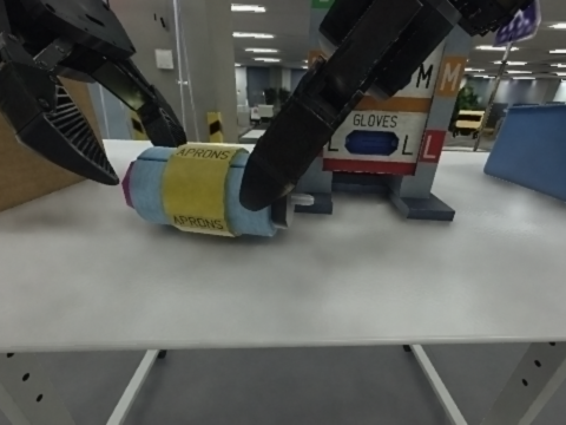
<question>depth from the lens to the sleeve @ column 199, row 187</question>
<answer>about 0.183 m</answer>
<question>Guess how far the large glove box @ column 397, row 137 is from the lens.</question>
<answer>about 0.260 m</answer>
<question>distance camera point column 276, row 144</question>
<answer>about 0.118 m</answer>
